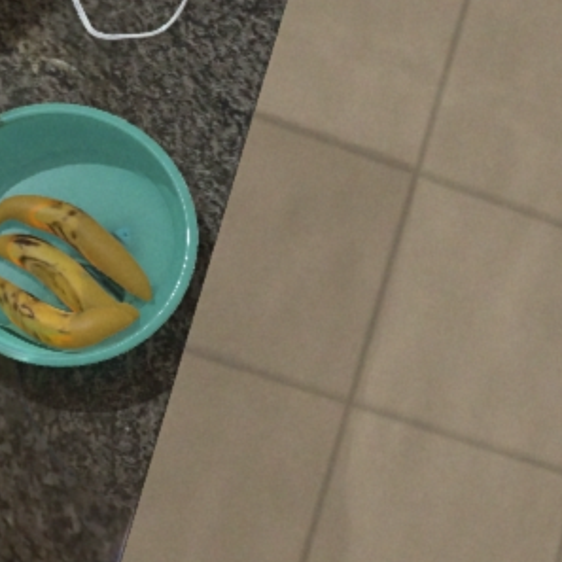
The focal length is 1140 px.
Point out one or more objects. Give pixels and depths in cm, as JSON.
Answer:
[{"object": "banana", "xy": [106, 260], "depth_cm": 117.1}]

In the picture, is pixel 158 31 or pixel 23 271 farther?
pixel 158 31

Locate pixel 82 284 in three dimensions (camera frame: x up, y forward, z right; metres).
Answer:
(-0.005, 1.159, -0.201)

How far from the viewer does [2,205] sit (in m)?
1.175

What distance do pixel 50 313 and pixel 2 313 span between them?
52mm

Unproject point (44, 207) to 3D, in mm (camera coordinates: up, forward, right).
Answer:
(74, 1171, -240)

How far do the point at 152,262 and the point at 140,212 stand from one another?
54mm

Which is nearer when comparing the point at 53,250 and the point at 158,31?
the point at 53,250

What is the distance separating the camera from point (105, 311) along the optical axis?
1147 millimetres

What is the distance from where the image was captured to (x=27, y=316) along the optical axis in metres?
1.144

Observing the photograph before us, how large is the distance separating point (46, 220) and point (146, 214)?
108mm

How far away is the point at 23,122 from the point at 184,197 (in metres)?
0.176

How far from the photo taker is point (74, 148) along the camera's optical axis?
1221mm

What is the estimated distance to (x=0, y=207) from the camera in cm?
117.5

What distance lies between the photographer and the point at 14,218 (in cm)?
117.9

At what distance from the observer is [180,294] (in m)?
1.119

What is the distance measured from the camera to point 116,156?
1.227m
